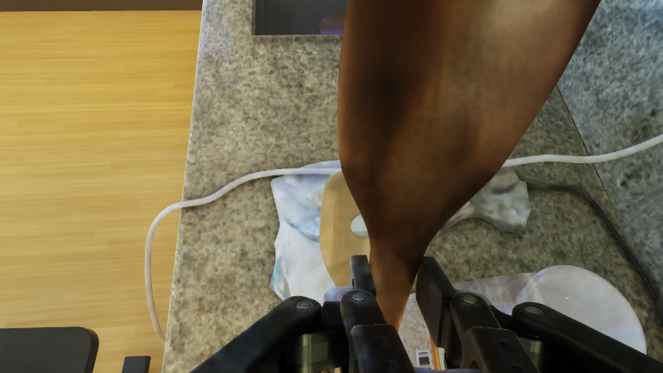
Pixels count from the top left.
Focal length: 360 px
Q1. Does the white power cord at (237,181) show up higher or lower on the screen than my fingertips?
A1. The white power cord at (237,181) is higher in the picture.

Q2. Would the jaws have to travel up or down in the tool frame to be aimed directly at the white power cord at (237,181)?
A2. For pointing at the white power cord at (237,181), the required vertical shift in gripper coordinates is down.

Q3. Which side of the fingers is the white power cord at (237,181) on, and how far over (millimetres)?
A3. 156 mm to the left, more or less.

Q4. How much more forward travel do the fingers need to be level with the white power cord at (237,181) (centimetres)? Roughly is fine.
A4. The white power cord at (237,181) is 33 cm ahead.

